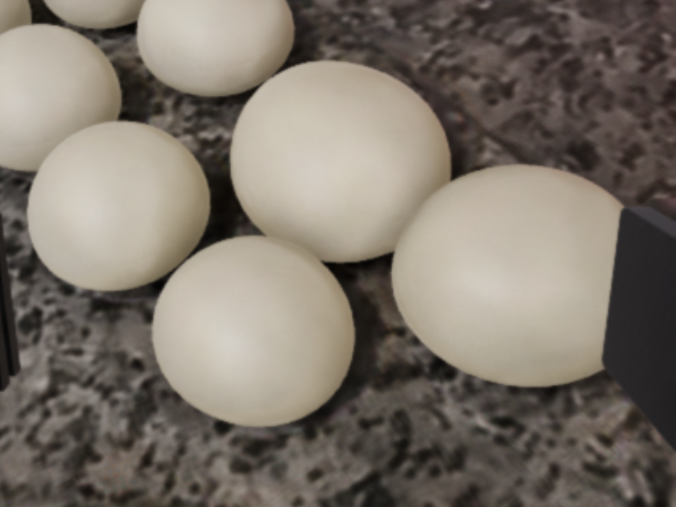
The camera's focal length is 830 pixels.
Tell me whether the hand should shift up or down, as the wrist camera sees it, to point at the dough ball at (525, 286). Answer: down
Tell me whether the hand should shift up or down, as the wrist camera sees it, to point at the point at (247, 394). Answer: down
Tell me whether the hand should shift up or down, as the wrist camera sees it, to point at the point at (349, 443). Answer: down
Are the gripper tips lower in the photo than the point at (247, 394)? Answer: no
